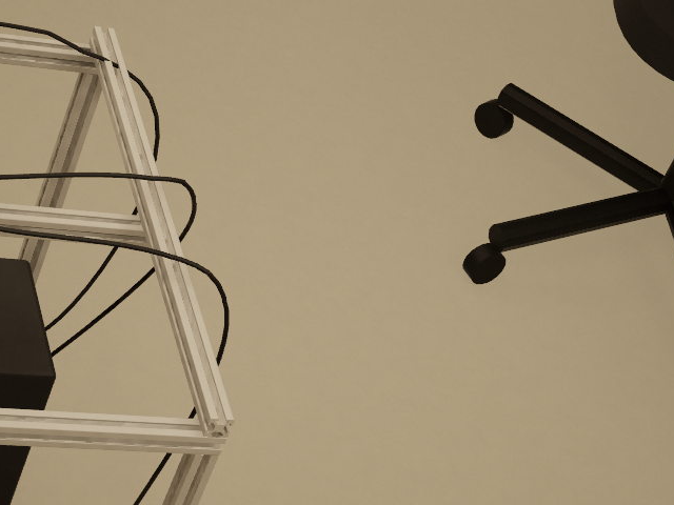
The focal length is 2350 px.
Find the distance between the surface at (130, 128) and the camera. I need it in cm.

The photo places the surface at (130, 128) at a depth of 204 cm.

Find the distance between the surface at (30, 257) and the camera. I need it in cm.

The photo places the surface at (30, 257) at a depth of 229 cm.

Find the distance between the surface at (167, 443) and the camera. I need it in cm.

The photo places the surface at (167, 443) at a depth of 181 cm.

